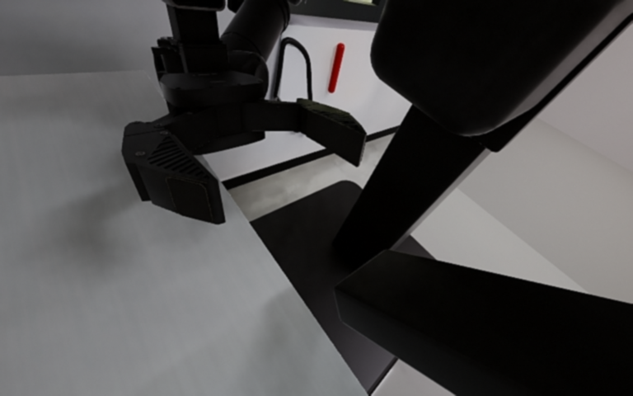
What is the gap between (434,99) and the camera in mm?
249

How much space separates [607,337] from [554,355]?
2.6 centimetres

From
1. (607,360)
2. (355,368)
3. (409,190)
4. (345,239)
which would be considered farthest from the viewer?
(345,239)

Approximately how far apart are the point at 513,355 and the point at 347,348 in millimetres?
605

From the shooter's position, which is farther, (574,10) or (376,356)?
(376,356)

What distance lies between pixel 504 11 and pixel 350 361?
69.4 centimetres

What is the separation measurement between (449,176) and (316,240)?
1.569 feet

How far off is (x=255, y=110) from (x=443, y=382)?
0.756 feet

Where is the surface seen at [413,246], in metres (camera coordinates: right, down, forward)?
(0.361, 0.180, 0.902)

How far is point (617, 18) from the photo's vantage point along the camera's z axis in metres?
0.200

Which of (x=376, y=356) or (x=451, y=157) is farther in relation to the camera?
(x=376, y=356)

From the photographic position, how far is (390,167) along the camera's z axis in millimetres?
530

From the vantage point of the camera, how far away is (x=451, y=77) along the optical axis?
228mm

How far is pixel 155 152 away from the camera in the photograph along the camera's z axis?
133mm

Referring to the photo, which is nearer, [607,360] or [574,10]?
[607,360]

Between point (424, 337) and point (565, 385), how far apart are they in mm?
52

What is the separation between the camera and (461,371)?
4.56 inches

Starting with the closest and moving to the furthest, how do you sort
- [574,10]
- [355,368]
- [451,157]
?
[574,10] < [451,157] < [355,368]

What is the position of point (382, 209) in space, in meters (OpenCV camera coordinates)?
(0.162, 0.029, 0.590)

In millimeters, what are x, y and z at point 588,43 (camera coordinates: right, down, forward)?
(229, -130, 203)

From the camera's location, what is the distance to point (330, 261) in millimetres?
772

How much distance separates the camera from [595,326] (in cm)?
11.1

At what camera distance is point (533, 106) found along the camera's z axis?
0.289 meters
